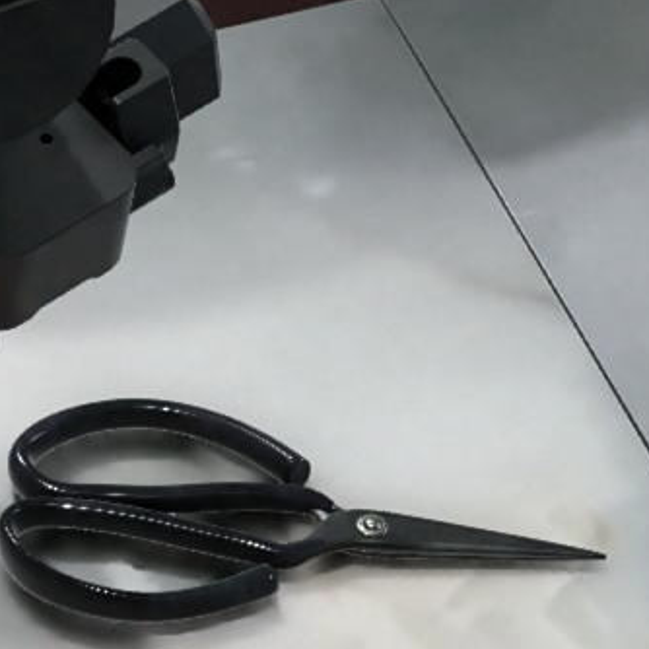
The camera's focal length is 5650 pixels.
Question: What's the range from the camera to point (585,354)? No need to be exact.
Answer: 5 feet

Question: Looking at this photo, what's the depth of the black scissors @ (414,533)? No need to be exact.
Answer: 5 feet

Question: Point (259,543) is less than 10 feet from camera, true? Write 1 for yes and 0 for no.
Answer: 1

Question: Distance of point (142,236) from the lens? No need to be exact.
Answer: 5 feet

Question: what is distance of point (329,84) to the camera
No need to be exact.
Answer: 6 feet

